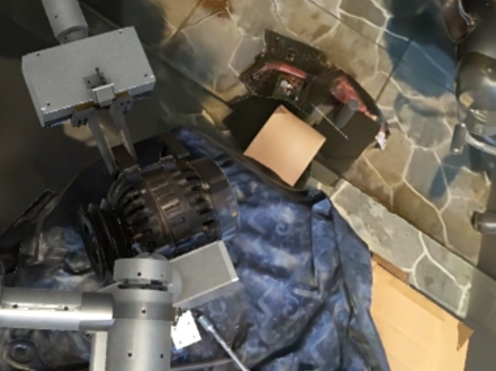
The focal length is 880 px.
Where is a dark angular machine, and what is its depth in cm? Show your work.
Position in the image: (342, 119)
Endpoints: (248, 88), (383, 143)
Size in the image = √((383 − 248)² + (143 − 88)²) = 146 px
Physical size ≈ 29.3 cm
Distance from the camera = focal length × physical size / size in the image = 880 × 29.3 / 146 = 176.6 cm
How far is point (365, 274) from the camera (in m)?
1.142
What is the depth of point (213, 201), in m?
1.046
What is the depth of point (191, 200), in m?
1.028
